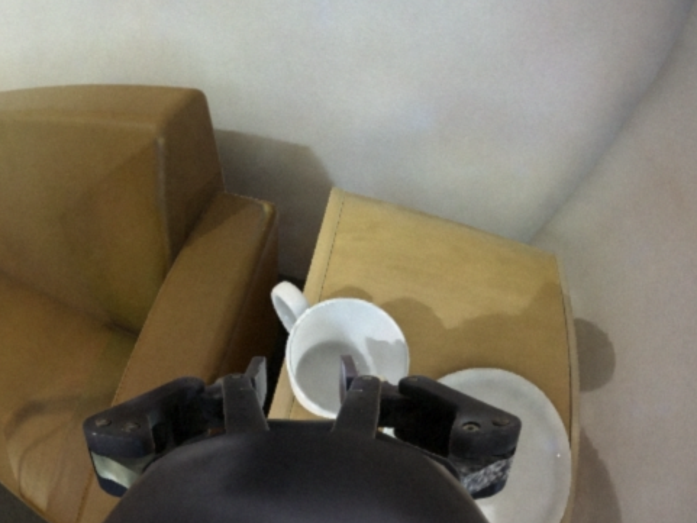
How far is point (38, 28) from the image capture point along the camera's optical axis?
1.115 ft

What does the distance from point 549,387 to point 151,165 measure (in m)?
0.555

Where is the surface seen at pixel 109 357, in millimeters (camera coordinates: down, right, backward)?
(194, -464, -501)

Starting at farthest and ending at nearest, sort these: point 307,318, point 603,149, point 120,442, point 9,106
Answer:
1. point 603,149
2. point 9,106
3. point 307,318
4. point 120,442

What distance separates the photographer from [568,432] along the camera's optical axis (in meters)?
0.319

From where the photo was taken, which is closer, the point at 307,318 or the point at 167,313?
the point at 307,318

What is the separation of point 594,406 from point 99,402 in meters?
0.869

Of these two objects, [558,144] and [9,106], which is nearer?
[9,106]

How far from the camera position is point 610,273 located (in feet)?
1.429

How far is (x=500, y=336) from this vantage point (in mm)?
373

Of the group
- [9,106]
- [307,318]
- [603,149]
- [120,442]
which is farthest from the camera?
[603,149]

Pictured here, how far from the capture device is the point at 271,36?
426 millimetres

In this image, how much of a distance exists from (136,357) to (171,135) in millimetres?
261

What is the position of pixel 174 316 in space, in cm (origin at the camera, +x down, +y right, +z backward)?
(6.8, -20.7, -34.9)

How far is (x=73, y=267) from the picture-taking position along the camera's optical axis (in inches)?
16.84

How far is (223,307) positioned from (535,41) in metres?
0.585

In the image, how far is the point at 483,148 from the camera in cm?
54.9

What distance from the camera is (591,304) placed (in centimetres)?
46.8

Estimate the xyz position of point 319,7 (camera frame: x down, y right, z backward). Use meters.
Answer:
(-0.374, -0.030, -0.380)

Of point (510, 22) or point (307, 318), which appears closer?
point (307, 318)

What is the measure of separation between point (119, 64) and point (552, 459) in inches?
38.04

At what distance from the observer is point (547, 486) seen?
274 mm

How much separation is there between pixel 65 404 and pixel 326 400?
22.10 inches
